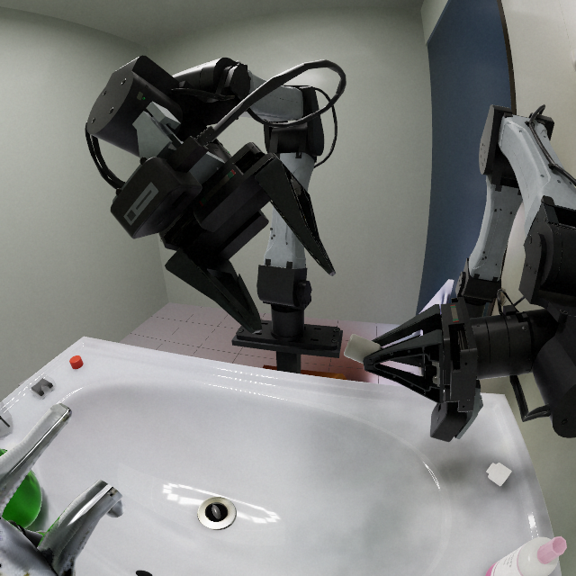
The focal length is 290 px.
- Which of these two is further from the camera: the sink drain stopper at pixel (x=215, y=515), the surface at (x=354, y=126)?
= surface at (x=354, y=126)
- Distance to the surface at (x=463, y=172) exceeds distance to the surface at (x=296, y=249) by how much? Report lengths in metres. No need to be exact. Just the number.
= 0.59
- what depth is the surface at (x=458, y=231) at
Report lengths in metres. No need to be exact. Just the number.
= 1.16
